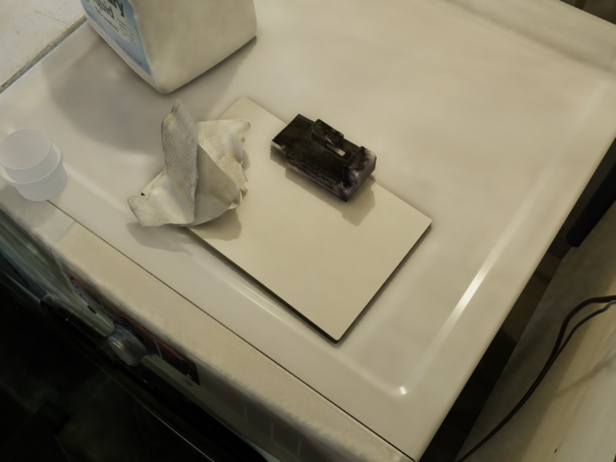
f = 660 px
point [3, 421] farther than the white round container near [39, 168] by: 926 mm
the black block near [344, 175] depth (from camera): 737 mm
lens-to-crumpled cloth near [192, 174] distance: 698 mm
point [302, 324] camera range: 703 mm
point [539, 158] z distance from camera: 797 mm
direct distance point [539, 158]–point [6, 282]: 1439 mm
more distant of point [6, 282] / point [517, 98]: Point [6, 282]
